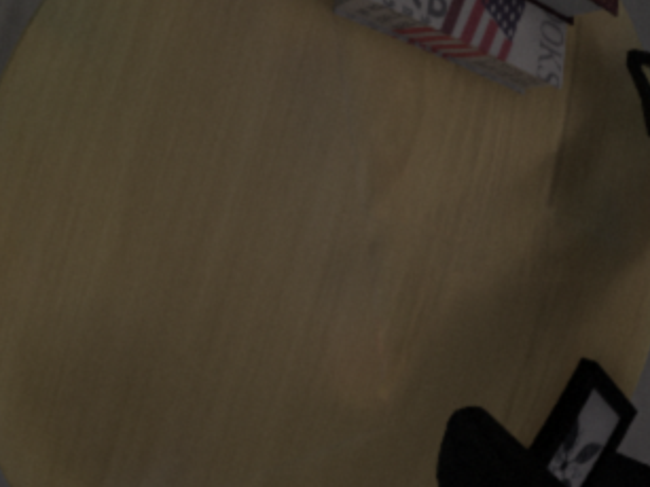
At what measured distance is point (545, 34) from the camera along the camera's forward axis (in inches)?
15.27

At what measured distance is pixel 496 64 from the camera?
391 millimetres

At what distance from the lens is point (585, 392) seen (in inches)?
19.47

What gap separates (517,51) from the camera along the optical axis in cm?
37.6

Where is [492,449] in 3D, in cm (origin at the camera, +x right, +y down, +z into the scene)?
(2.7, 3.2, 9.2)

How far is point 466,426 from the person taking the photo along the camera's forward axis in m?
0.101

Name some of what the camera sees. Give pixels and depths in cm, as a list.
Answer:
- thick white book (498, 20): 36.5 cm

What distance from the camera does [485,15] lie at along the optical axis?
359mm

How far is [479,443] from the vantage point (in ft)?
0.312

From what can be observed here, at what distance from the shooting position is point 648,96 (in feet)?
1.430
